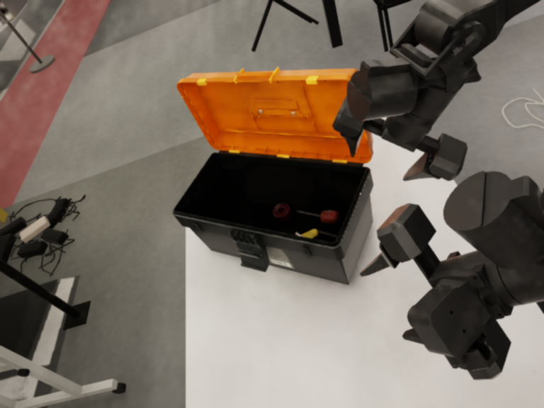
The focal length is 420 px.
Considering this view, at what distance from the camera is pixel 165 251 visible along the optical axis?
2064 millimetres

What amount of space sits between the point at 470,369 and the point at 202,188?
0.640 metres

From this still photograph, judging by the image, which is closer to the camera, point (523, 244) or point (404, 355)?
point (523, 244)

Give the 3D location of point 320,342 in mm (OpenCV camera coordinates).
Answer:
(84, 239, 717)

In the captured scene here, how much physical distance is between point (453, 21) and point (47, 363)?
206.6cm

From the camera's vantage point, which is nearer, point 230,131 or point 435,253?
point 435,253

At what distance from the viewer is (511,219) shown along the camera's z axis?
30.2 centimetres

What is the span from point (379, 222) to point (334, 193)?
110mm

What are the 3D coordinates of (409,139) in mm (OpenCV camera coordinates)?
(184, -86, 558)

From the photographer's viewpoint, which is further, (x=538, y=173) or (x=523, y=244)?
(x=538, y=173)

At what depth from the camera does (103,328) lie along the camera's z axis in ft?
6.161

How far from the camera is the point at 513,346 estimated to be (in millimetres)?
615

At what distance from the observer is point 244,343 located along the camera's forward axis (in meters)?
0.763

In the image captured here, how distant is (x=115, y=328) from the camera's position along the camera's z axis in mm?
1855

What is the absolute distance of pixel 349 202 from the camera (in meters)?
0.822

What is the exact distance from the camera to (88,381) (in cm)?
172.2

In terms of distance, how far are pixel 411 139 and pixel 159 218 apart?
187.3 cm

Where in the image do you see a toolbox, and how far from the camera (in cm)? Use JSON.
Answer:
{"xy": [259, 163], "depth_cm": 85.9}
